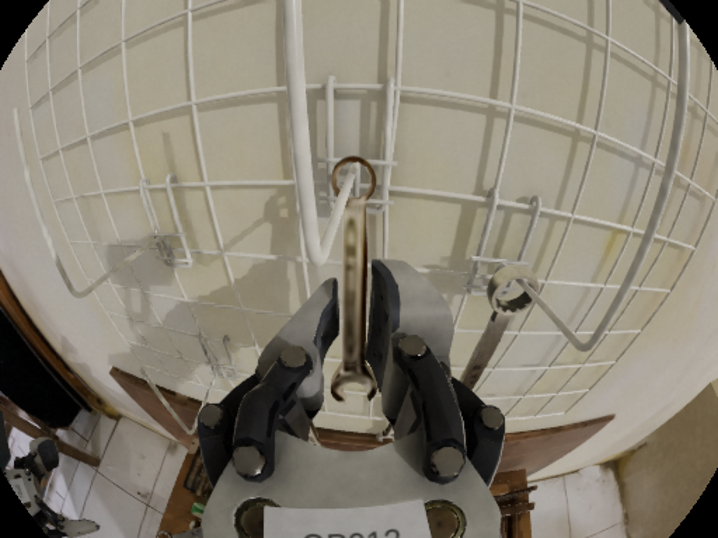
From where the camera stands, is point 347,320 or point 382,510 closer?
point 382,510

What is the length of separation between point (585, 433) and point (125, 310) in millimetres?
760

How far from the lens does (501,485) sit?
342 millimetres

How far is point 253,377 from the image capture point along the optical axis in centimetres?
8.4

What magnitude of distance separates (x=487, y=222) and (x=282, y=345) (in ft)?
0.396

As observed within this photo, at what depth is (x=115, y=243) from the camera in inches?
7.45

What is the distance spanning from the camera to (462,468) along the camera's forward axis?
48mm

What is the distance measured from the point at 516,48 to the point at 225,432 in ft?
0.618

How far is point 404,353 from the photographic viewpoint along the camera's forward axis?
73mm

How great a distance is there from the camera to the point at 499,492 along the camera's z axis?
332mm

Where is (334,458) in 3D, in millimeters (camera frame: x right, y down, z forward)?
(-6, 44, 56)

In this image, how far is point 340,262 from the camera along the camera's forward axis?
17.4 cm

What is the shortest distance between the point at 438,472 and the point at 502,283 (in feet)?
0.344

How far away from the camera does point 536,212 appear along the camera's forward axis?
0.440ft

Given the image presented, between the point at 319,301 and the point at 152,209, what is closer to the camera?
the point at 319,301

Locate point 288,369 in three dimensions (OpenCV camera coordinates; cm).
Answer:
(-2.0, 2.8, 7.5)

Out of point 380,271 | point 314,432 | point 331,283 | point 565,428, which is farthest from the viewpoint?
point 565,428
